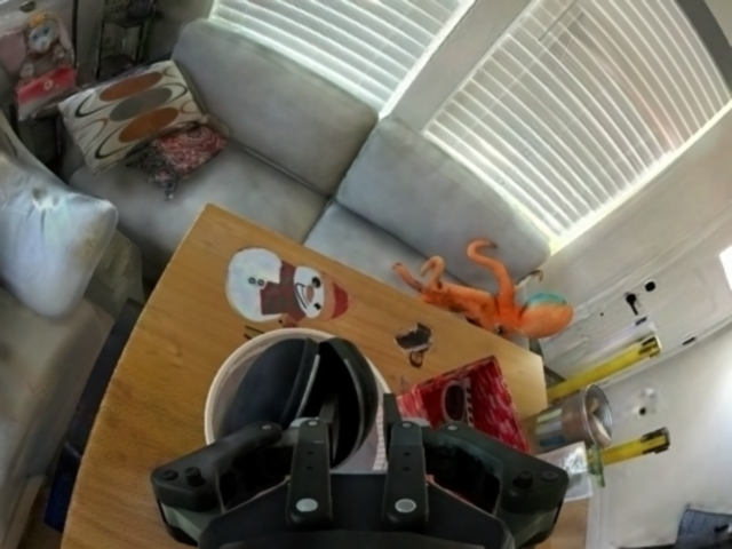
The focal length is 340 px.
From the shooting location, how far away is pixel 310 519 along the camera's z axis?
67 mm

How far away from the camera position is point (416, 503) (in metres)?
0.073

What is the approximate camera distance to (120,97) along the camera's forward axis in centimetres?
75.6

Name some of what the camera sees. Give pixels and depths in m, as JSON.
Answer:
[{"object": "barrier post", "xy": [591, 375], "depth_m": 1.278}, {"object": "patterned cushion", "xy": [116, 126], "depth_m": 0.765}, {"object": "toy box", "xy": [50, 87], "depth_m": 0.708}]

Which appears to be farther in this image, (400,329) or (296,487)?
(400,329)

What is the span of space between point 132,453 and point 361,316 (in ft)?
0.958

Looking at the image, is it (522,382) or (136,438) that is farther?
(522,382)

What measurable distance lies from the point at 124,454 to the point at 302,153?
3.776 ft

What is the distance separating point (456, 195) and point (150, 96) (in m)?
1.131

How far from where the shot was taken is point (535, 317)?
1.042 m

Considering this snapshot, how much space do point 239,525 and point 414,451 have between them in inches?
2.37

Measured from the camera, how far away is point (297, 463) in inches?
3.62

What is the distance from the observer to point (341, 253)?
3.985ft

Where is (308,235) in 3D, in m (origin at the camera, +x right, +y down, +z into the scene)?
(-0.210, -0.144, 1.210)

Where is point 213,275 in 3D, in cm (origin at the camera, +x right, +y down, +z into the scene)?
(-16.1, 0.1, 33.1)

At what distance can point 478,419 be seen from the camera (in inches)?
14.32

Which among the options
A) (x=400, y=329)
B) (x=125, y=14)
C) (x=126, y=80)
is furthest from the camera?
(x=125, y=14)

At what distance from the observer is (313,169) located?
122.5cm
